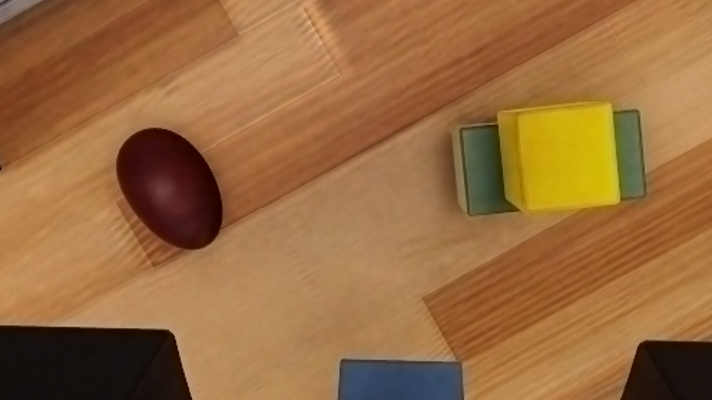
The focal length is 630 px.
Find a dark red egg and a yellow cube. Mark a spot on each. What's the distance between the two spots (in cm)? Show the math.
Dark red egg: pixel (194, 208), depth ≈ 23.0 cm
Yellow cube: pixel (579, 169), depth ≈ 18.2 cm
Gap across the image ≈ 12.7 cm
Depth gap = 23.0 - 18.2 = 4.8 cm
Distance = sqrt(gap across the image^2 + depth gap^2) = sqrt(12.7^2 + 4.8^2) = 13.6 cm
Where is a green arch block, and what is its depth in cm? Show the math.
Location: (472, 155)
Opposite edges: (480, 123), (489, 214)
Span in pixels = sqrt((489 - 480)^2 + (214 - 123)^2) = 91 px
Physical span ≈ 3.1 cm
Depth = focal length * physical span / span in pixels = 630 * 3.1 / 91 = 21.5 cm
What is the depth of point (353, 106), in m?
0.240
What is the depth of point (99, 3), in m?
0.237
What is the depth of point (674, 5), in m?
0.239
